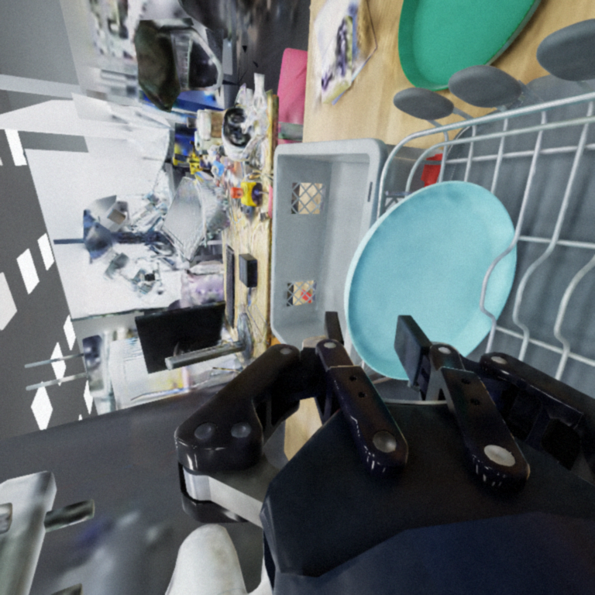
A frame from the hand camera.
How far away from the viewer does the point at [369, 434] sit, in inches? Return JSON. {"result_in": 2.9}
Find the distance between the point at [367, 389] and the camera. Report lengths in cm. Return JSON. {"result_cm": 9.1}
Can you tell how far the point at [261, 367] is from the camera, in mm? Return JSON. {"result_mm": 108}
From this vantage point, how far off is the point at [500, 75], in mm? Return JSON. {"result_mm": 207}
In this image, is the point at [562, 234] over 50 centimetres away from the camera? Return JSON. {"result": false}
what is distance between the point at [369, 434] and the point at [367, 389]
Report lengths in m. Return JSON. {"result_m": 0.018}
